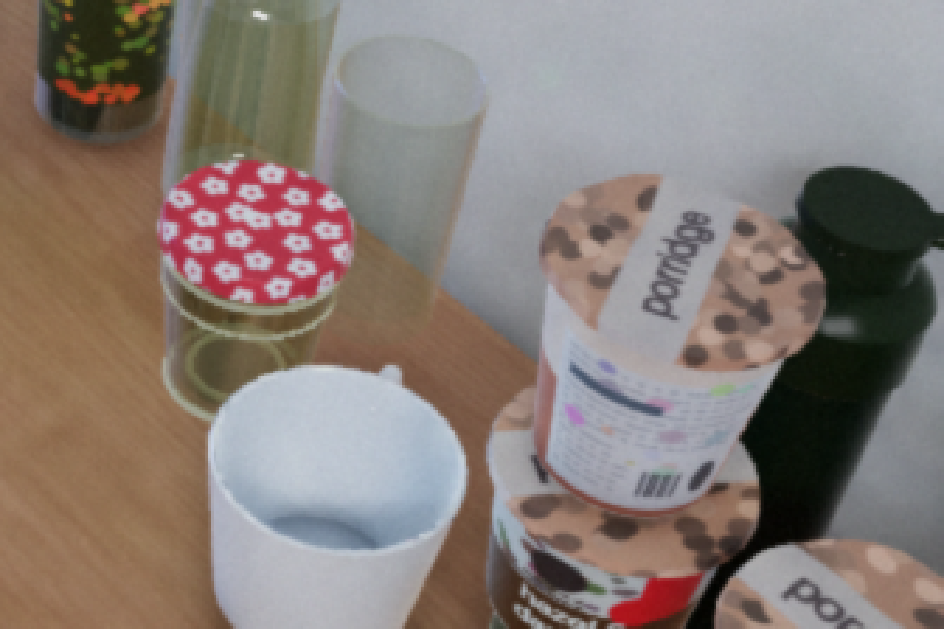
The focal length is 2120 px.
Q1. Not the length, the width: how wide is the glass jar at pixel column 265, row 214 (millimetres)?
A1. 82

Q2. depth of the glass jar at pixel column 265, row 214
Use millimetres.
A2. 883

